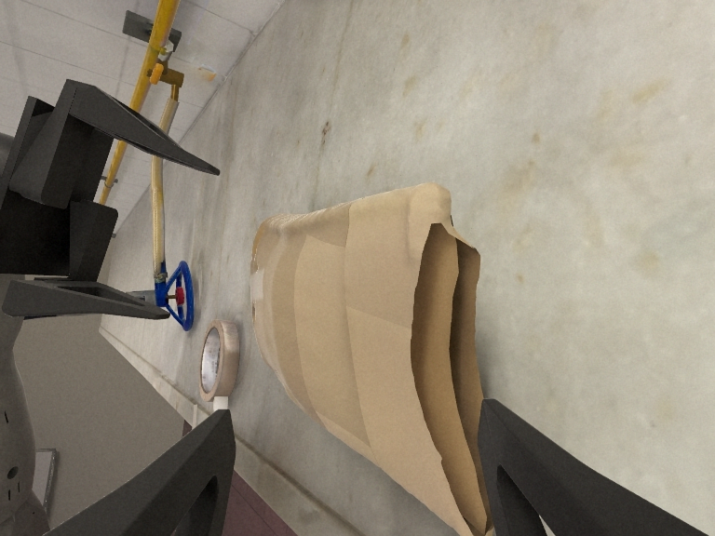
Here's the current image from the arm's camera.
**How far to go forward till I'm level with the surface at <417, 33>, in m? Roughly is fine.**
0.26 m.

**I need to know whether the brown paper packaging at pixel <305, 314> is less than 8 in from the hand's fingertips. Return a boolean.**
True

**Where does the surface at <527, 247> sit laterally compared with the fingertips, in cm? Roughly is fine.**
Right 8 cm.

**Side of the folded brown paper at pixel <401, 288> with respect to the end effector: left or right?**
Right.

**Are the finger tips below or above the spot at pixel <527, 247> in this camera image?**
Below.

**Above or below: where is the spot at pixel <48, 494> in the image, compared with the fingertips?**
Below.

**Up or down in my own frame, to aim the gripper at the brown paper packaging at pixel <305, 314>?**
Down.

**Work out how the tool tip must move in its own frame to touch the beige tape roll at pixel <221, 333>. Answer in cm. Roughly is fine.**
Left 15 cm, down 21 cm and forward 36 cm.

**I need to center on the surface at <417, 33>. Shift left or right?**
Right.

